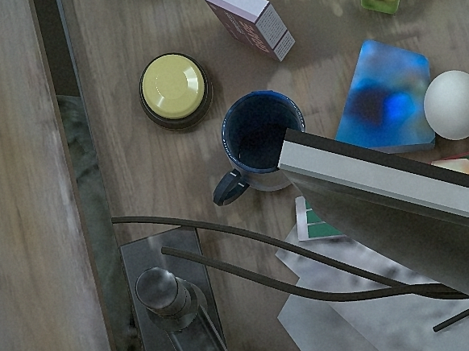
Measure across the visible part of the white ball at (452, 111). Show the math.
True span ≈ 6.9 cm
Opposite edges: (448, 139), (459, 70)
Span in the image = √((459 − 448)² + (139 − 70)²) = 70 px
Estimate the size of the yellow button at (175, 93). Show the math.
True span ≈ 8.4 cm
Opposite edges: (162, 53), (188, 129)
Span in the image = √((188 − 162)² + (129 − 53)²) = 80 px
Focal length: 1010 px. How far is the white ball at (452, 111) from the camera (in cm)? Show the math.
Distance from the camera = focal length × true span / span in the image = 1010 × 6.9 / 70 = 99.6 cm
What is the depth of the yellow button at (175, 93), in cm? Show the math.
Distance from the camera = focal length × true span / span in the image = 1010 × 8.4 / 80 = 106.0 cm
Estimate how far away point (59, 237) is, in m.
0.990
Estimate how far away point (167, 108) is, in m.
1.044
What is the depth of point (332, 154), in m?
0.564
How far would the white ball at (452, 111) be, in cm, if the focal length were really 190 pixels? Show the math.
Distance from the camera = focal length × true span / span in the image = 190 × 6.9 / 70 = 18.7 cm
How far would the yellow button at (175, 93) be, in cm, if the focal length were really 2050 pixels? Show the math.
Distance from the camera = focal length × true span / span in the image = 2050 × 8.4 / 80 = 215.2 cm
